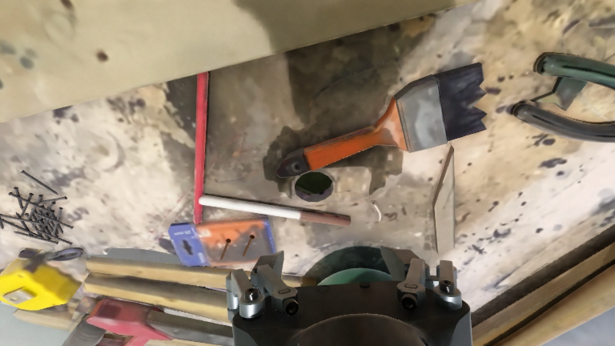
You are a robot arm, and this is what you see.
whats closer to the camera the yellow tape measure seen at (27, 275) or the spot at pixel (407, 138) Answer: the spot at pixel (407, 138)
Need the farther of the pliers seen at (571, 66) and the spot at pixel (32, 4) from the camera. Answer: the pliers seen at (571, 66)
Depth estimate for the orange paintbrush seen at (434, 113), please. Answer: approximately 0.22 metres
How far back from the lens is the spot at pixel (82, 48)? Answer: approximately 0.19 metres
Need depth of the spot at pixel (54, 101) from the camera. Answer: approximately 0.21 metres
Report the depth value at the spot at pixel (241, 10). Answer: approximately 0.17 metres
